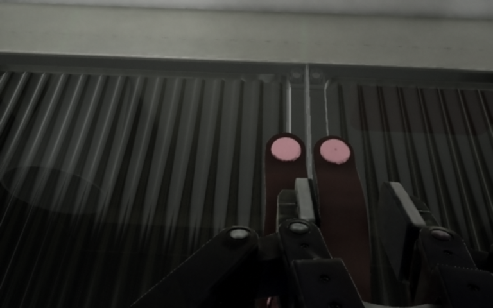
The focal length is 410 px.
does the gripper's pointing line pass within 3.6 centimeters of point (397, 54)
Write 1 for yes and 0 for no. 0
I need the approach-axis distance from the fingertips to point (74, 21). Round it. approximately 12 centimeters
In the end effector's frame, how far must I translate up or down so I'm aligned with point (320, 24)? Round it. 7 centimeters up
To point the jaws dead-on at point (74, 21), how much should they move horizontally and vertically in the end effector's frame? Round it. 16 centimeters to the left, 7 centimeters up
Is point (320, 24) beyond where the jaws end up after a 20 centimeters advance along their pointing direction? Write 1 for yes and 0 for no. 0
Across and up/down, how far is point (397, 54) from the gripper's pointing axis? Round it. 5 centimeters to the right, 5 centimeters up
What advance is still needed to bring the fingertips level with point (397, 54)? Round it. approximately 10 centimeters
